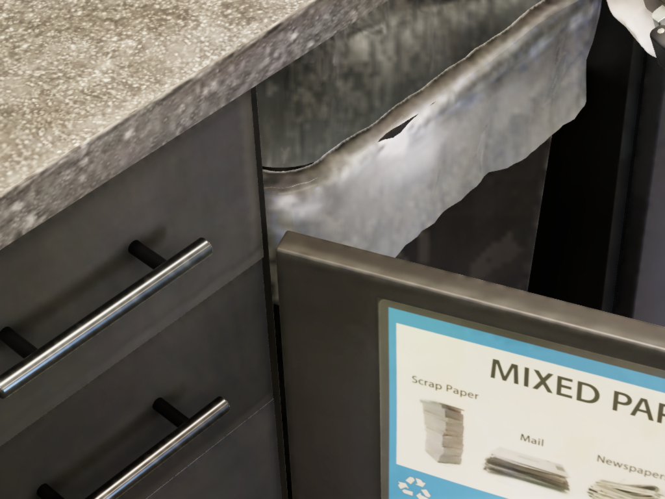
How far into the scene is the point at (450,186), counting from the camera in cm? 128
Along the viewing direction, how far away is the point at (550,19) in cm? 127
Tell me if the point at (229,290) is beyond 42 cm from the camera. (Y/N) Y
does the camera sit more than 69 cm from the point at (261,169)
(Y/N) Y
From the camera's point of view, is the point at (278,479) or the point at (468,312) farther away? point at (278,479)
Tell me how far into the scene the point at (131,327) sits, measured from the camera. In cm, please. 100
